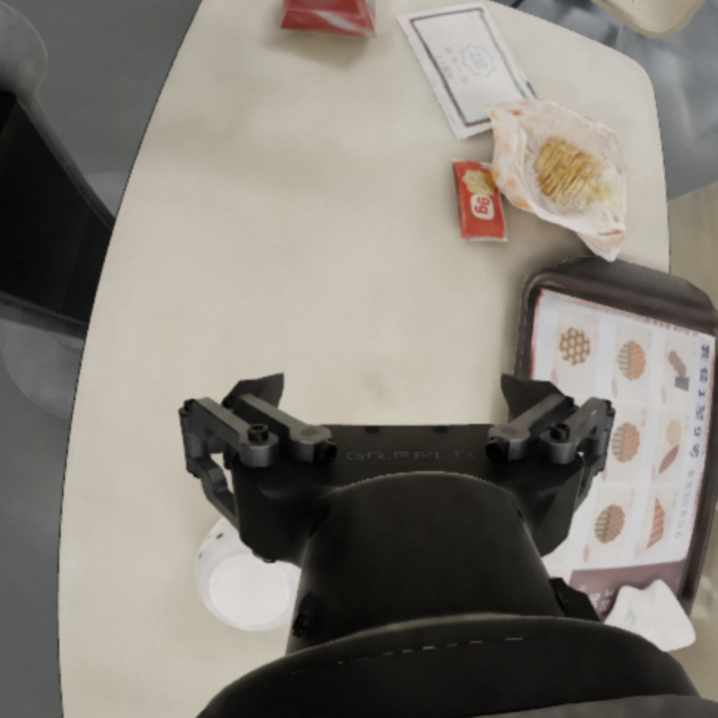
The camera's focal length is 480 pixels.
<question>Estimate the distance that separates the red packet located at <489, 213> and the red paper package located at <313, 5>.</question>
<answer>28.6cm</answer>
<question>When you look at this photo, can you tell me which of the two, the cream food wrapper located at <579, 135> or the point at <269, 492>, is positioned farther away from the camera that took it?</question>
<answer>The cream food wrapper located at <579, 135></answer>
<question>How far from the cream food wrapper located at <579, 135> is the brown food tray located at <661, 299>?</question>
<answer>19.1cm</answer>
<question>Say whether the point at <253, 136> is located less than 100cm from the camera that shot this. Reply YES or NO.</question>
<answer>YES</answer>
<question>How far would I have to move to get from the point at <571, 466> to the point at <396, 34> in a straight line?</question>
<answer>50.9cm</answer>
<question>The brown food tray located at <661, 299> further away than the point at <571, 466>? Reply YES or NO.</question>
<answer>YES</answer>
